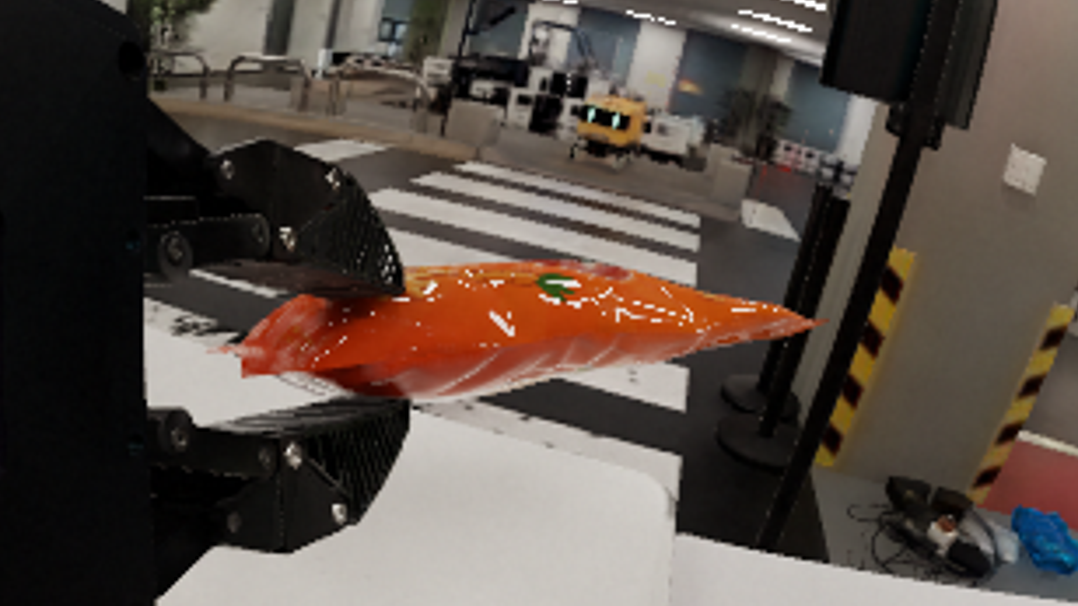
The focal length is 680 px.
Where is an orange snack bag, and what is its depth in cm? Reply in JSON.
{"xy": [449, 320], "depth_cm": 18.2}
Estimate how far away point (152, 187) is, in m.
0.102
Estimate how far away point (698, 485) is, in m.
2.020
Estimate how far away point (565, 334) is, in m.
0.199
